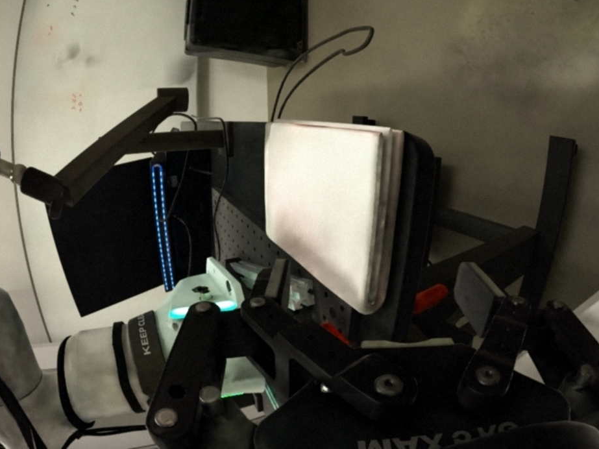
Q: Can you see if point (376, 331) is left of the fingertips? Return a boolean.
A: False
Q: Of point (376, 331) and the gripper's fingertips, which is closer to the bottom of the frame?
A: Point (376, 331) is nearer the bottom of the frame than the gripper's fingertips.
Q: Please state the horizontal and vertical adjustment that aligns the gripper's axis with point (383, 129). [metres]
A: To center point (383, 129) on the tool axis, the gripper moves 0.010 m to the right and 0.069 m up.
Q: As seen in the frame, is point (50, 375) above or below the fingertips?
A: In the frame, point (50, 375) is below the fingertips.
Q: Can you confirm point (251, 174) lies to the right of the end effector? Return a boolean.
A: False
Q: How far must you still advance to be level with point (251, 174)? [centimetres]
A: Approx. 29.3 cm.
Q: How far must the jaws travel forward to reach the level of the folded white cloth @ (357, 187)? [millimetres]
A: 49 mm along the approach axis.
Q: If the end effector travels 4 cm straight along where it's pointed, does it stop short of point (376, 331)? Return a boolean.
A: True
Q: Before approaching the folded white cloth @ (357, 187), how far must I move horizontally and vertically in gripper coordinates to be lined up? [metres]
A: Move the gripper 0.005 m to the left and 0.032 m up.
